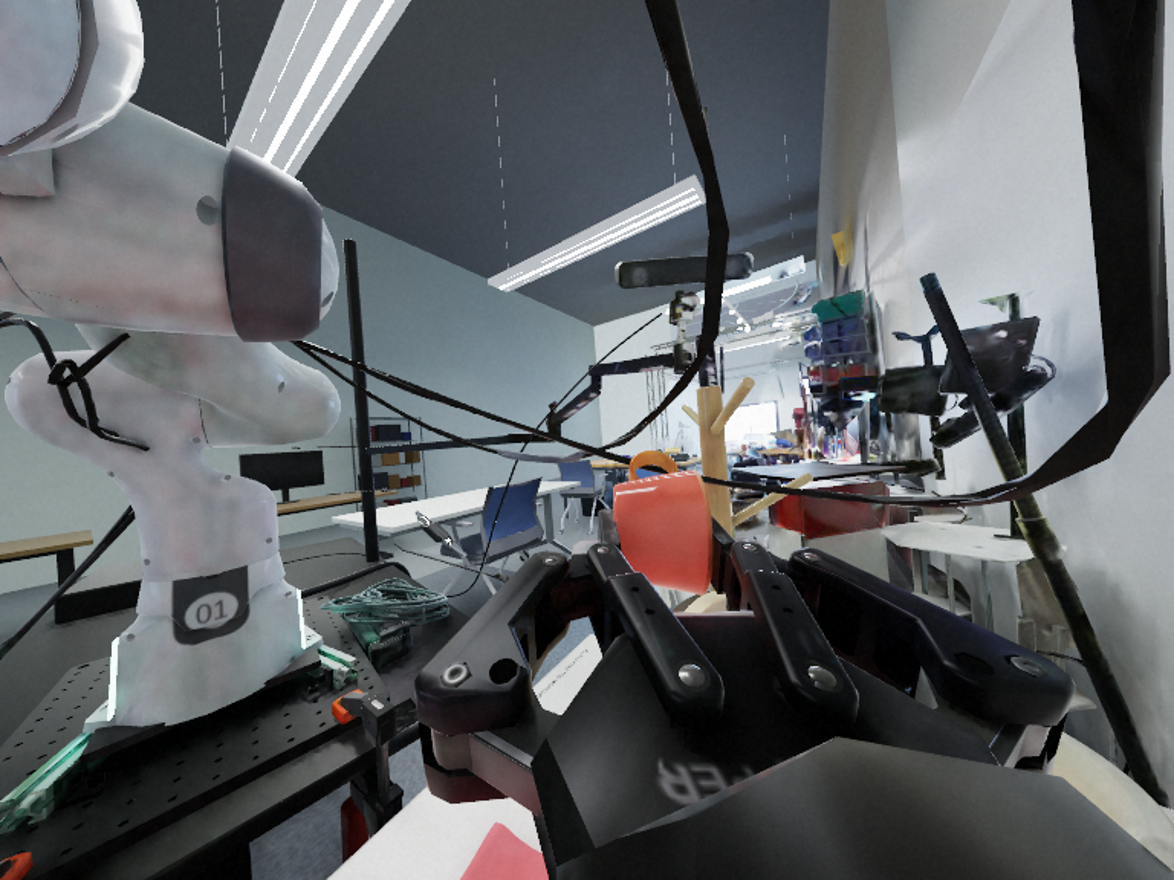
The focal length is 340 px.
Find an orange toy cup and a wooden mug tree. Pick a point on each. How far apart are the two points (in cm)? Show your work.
Orange toy cup: pixel (682, 530), depth ≈ 14.1 cm
Wooden mug tree: pixel (711, 407), depth ≈ 31.3 cm
Gap across the image ≈ 10.1 cm
Depth gap = 31.3 − 14.1 = 17.2 cm
Total distance = √(gap across the image² + depth gap²) = √(10.1² + 17.2²) = 19.9 cm
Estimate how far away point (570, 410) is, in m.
0.670
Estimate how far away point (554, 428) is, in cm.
73.7
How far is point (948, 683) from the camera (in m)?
0.073
